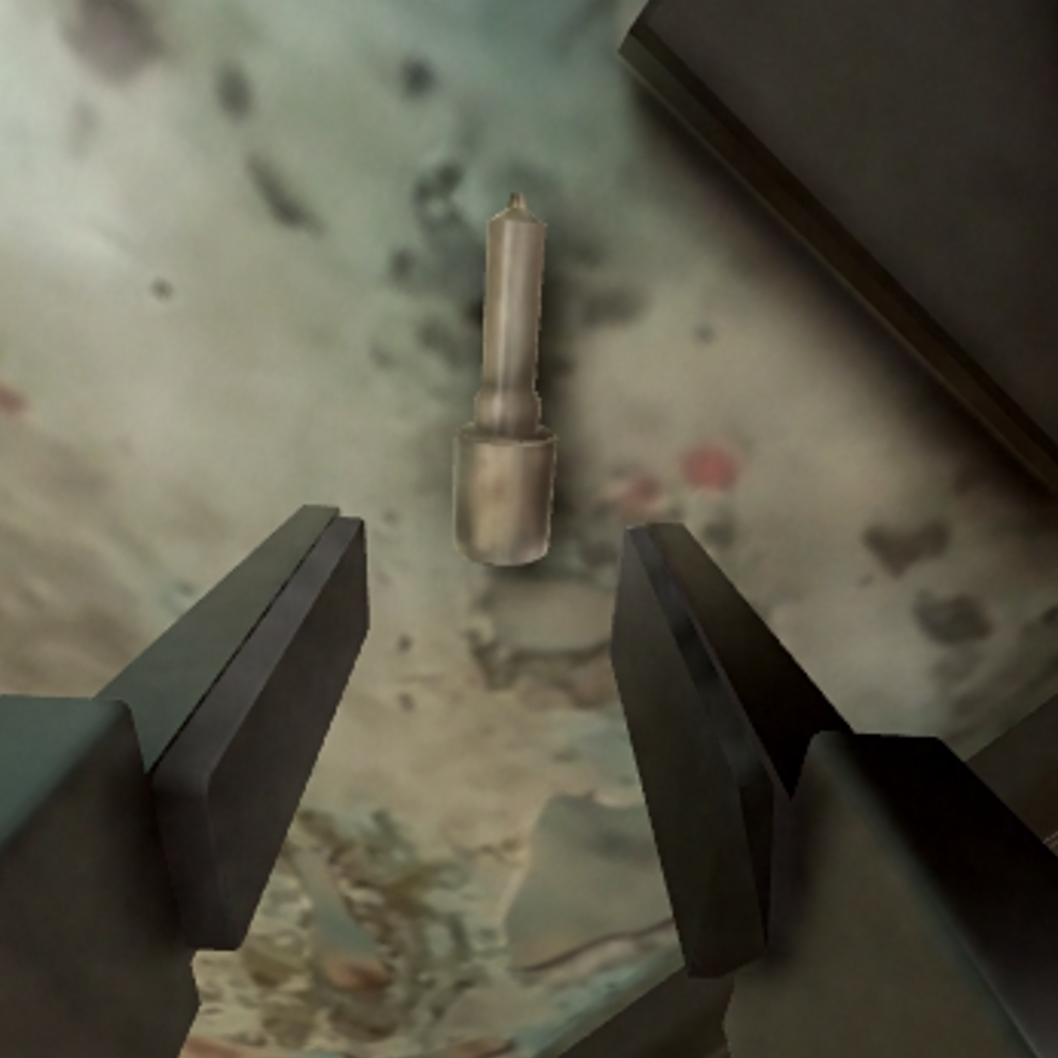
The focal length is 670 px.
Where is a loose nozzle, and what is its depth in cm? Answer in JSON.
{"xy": [512, 487], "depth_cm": 8.7}
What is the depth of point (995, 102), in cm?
7.2
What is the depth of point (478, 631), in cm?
11.3
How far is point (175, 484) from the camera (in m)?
0.102
